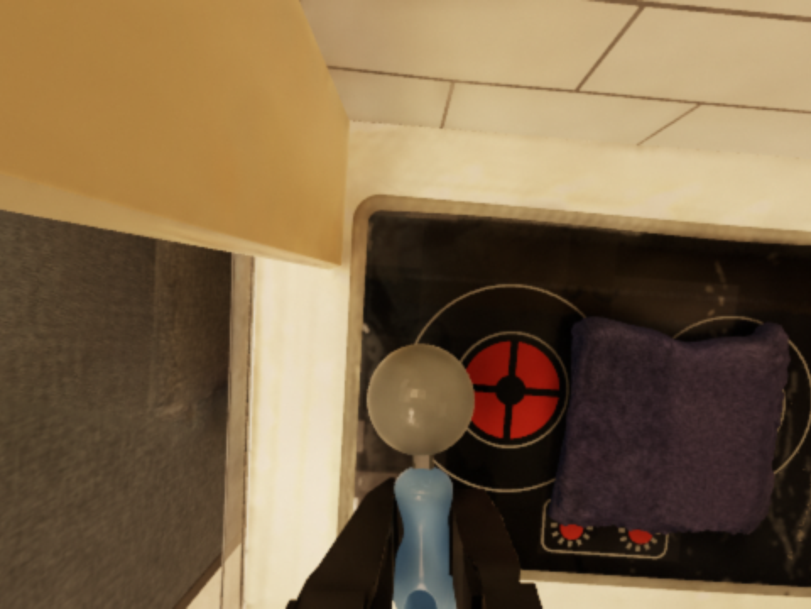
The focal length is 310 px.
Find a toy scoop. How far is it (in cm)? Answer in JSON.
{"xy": [431, 420], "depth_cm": 9.0}
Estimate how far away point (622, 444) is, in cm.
14.4
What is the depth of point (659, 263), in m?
0.156
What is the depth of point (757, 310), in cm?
15.8
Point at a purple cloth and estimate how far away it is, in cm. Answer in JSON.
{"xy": [693, 420], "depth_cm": 14.6}
